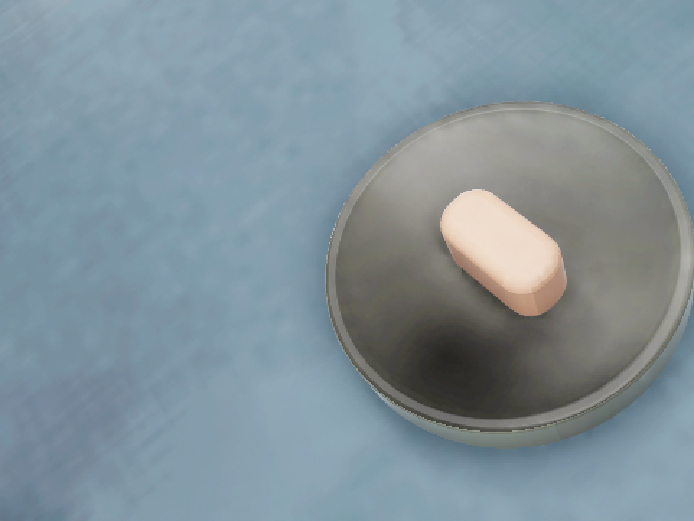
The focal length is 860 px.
The dark grey pot lid at pixel (486, 227) appears at a camera distance of 13 centimetres.
The depth of point (277, 58) is 18 centimetres.
Going straight from point (233, 75) to the dark grey pot lid at pixel (486, 227) covers 8 centimetres.
Between point (336, 397) and point (277, 58), the distance is 8 centimetres.
Point (159, 420) and point (39, 302) are 4 centimetres apart.
The camera is separated from point (517, 449) by 13 centimetres.
